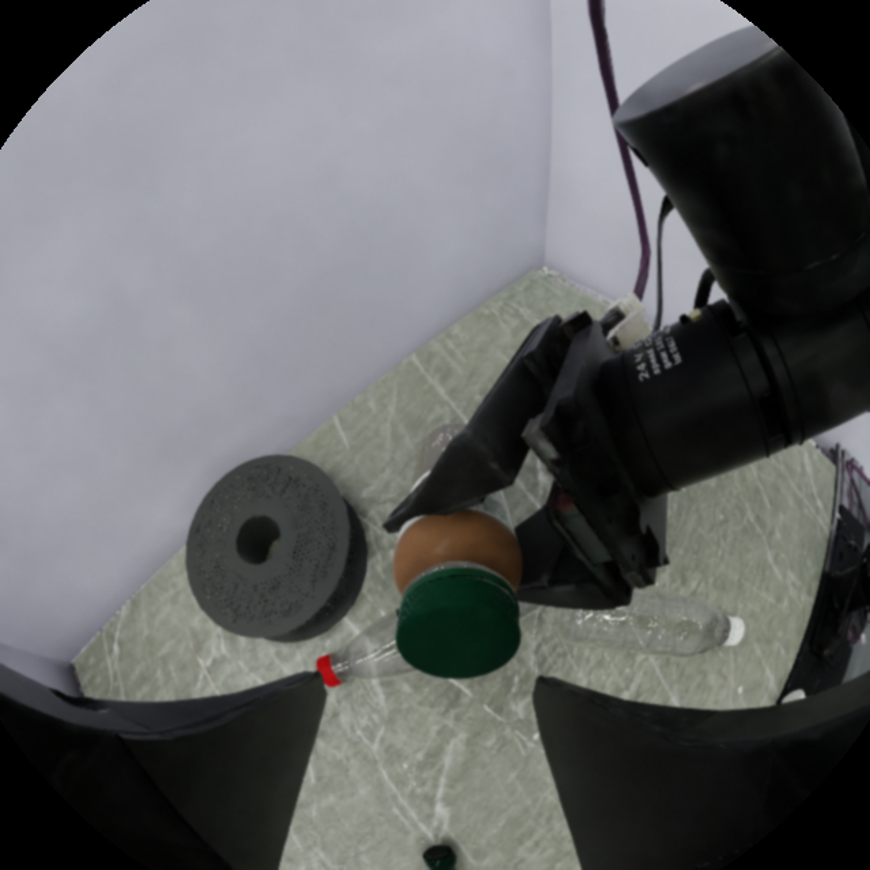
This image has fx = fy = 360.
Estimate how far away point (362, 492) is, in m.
0.415
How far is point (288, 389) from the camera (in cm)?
42.3
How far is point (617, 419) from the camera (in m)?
0.104
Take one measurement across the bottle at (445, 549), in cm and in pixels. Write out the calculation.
Physical size ~ 4.8 cm
Edge pixels: (395, 546), (521, 554)
Apparent size = sqrt((521 - 395)**2 + (554 - 546)**2) = 126 px
